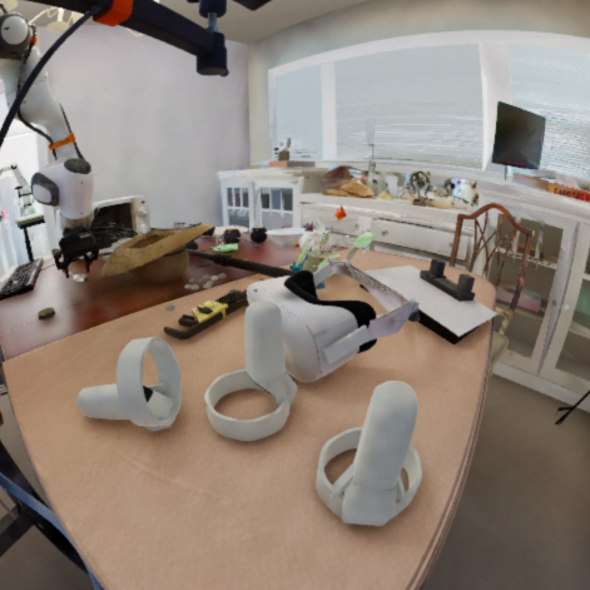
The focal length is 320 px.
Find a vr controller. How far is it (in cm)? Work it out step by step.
Location: (268, 331)
Edge pixels: (230, 437), (283, 330)
Size in the image = √((283 - 230)² + (437 - 330)²) = 119 px
Real size ≈ 12.0 cm
Distance = focal length × real size / size in the image = 320 × 12.0 / 119 = 32.3 cm
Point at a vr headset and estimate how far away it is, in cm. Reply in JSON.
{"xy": [320, 328], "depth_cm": 35.1}
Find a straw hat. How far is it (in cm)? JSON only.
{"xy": [157, 249], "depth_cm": 64.0}
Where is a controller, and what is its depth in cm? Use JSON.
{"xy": [143, 408], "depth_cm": 25.9}
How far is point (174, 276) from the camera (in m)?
0.76
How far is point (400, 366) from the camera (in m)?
0.41
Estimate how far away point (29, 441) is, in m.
0.27
